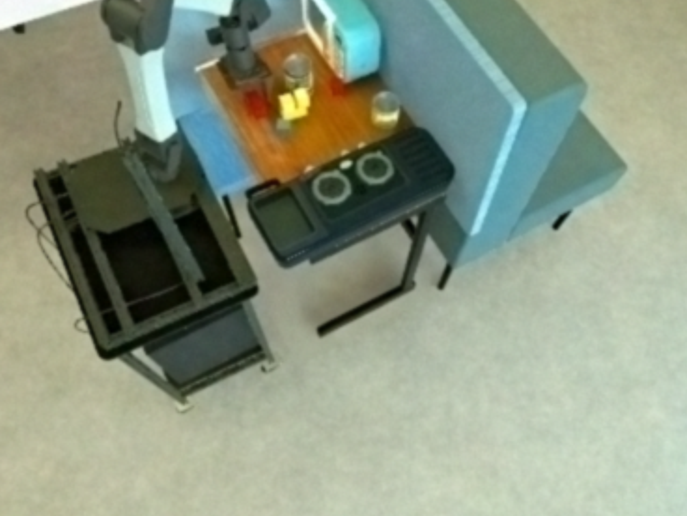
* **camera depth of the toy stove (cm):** 121
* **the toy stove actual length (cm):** 47
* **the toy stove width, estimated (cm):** 18
